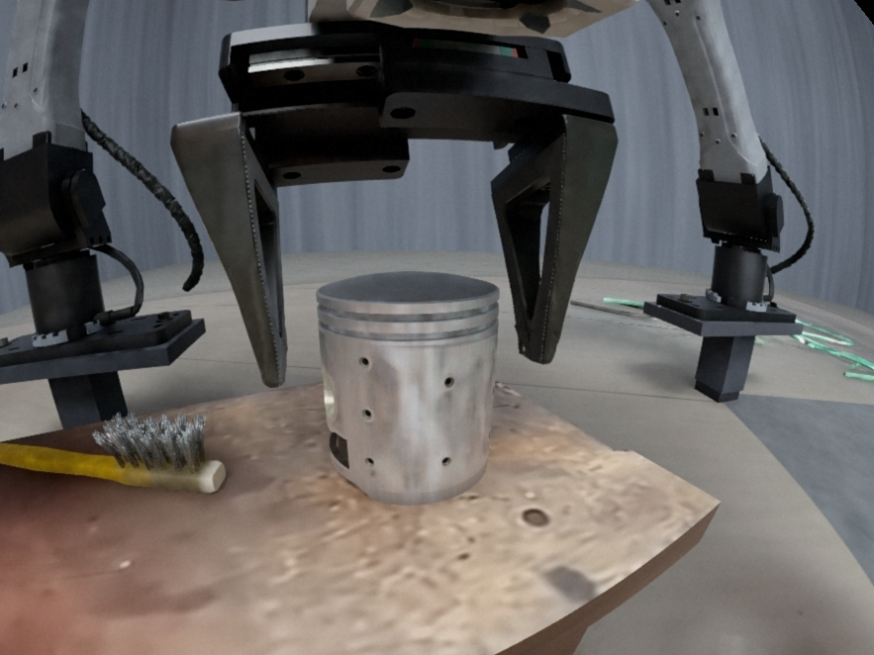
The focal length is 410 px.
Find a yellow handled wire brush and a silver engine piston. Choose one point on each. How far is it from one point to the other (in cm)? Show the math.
Yellow handled wire brush: at (175, 449), depth ≈ 11.9 cm
Silver engine piston: at (388, 337), depth ≈ 10.0 cm
Difference in the image plane ≈ 7.5 cm
Depth difference = 11.9 − 10.0 = 1.9 cm
Distance = √(difference in the image plane² + depth difference²) = √(7.5² + 1.9²) = 7.7 cm
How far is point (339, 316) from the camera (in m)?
0.105
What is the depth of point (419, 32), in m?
0.082
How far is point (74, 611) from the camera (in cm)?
7.1
